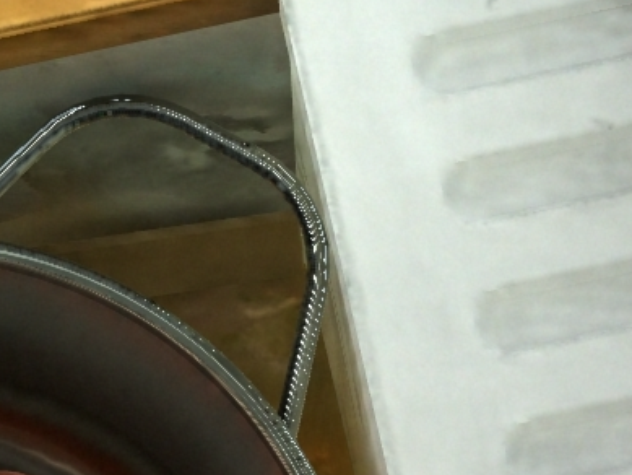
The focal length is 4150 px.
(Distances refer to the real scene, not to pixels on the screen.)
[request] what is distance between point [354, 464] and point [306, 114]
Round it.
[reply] approx. 9 cm
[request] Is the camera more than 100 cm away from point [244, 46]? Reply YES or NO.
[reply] NO
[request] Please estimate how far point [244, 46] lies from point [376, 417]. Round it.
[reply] approx. 7 cm
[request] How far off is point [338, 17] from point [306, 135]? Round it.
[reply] approx. 3 cm
